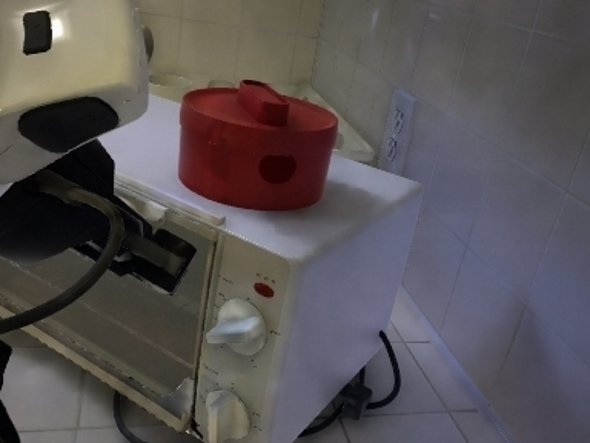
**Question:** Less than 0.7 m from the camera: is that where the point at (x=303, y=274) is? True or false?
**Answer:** True

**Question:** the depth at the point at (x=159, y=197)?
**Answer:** 0.420 m

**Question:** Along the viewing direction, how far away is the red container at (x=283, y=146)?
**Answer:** 0.409 m

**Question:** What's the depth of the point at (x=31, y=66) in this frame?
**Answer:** 0.210 m

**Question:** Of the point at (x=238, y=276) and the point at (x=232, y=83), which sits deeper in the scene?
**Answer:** The point at (x=232, y=83)

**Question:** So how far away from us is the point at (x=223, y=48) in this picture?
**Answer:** 1.164 m

